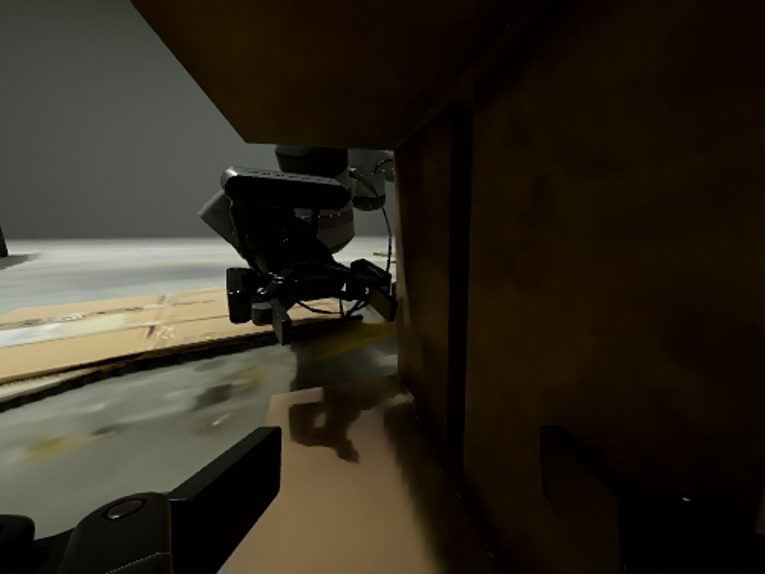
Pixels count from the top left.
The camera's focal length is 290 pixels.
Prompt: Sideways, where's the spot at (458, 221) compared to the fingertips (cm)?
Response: right 4.8 centimeters

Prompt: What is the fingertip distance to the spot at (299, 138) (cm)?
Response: 25.5 centimeters

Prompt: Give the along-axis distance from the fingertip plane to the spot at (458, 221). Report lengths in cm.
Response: 22.3 centimeters

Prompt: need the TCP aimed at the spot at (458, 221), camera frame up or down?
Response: up

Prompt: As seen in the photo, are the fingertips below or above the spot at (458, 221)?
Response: below

